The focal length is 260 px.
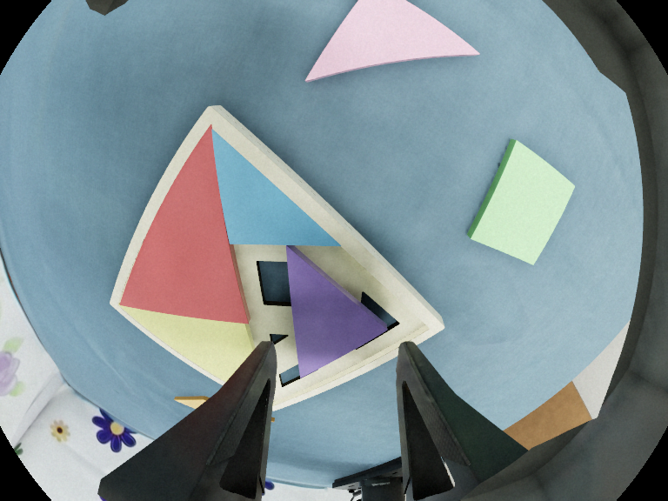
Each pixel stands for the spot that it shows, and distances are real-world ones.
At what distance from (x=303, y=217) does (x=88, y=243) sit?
0.433 feet

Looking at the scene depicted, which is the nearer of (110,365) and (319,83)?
(319,83)

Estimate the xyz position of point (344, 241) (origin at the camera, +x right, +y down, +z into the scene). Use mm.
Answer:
(4, -3, 91)

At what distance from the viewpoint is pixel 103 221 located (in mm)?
95

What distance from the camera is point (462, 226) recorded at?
9.4 cm

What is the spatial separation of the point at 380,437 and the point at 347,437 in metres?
0.03

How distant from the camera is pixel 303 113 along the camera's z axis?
7.6cm

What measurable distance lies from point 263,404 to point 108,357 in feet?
0.67

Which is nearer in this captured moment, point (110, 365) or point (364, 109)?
point (364, 109)

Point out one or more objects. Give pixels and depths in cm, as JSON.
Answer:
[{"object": "tangram board", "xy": [373, 269], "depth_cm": 9.6}]

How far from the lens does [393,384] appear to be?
0.15m

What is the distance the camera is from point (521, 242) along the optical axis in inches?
3.63

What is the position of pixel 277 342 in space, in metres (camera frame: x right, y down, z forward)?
(-0.029, 0.047, 0.125)

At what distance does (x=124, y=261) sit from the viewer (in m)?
0.10

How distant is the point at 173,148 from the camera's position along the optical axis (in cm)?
8.0

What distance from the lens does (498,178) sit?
8.1 centimetres

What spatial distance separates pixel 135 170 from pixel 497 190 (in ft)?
0.48

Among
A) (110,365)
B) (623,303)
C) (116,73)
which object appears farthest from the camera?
(110,365)
